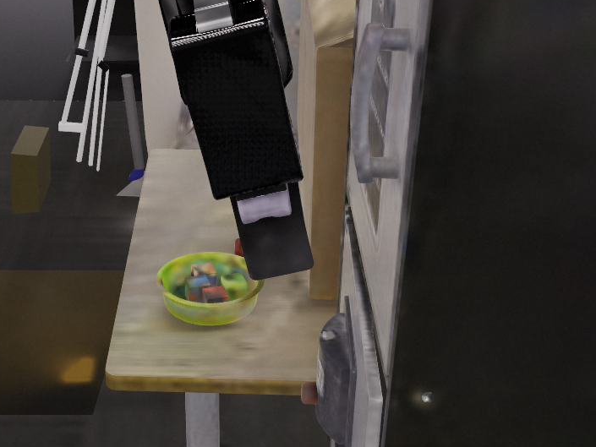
Estimate how far the fridge door @ (x=352, y=371) lies from the surface at (x=409, y=166) in the physical scene.
I get 218 millimetres.
Where along the depth axis is the fridge door @ (x=352, y=371), counting from the camera?
Maybe 755 millimetres.
Range to the surface at (x=336, y=354)?
Around 788 millimetres.
